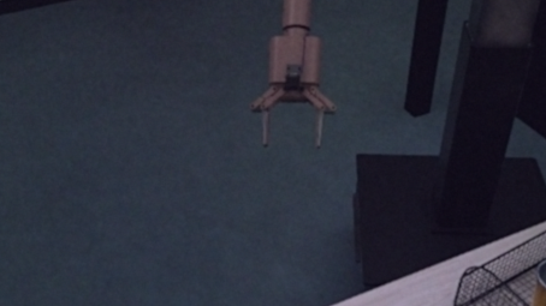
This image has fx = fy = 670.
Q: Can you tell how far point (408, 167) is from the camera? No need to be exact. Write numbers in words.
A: two hundred fifteen centimetres
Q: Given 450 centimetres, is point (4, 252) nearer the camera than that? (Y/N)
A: Y
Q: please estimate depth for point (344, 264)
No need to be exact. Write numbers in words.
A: two hundred twenty-five centimetres
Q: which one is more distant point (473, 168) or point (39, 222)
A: point (39, 222)
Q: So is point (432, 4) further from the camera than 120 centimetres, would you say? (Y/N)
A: Y
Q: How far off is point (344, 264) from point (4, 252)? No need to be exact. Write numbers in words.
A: one hundred eighteen centimetres
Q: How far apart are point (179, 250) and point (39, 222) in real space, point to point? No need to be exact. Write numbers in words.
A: fifty-five centimetres
